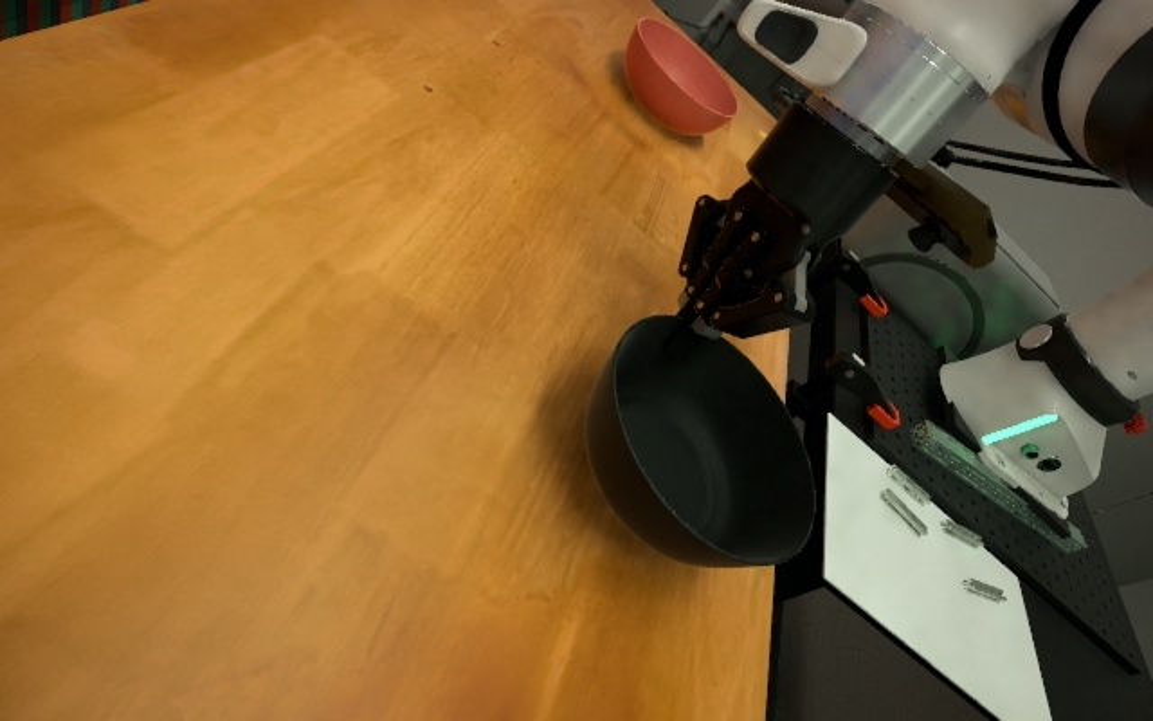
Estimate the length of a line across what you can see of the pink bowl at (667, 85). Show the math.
Physical size: about 15.5 cm
Edges: (630, 38), (720, 127)
Apparent size = sqrt((720 - 630)^2 + (127 - 38)^2) = 127 px
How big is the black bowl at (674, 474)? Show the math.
Physical size: about 16.3 cm
Edges: (606, 362), (797, 553)
Apparent size = sqrt((797 - 606)^2 + (553 - 362)^2) = 270 px
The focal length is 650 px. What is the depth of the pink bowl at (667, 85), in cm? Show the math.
Depth = focal length * physical size / apparent size = 650 * 15.5 / 127 = 79.3 cm
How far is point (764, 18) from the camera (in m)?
0.349
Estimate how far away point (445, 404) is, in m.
0.398
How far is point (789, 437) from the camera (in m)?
0.455
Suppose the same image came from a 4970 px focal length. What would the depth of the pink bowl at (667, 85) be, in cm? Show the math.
Depth = focal length * physical size / apparent size = 4970 * 15.5 / 127 = 606.6 cm
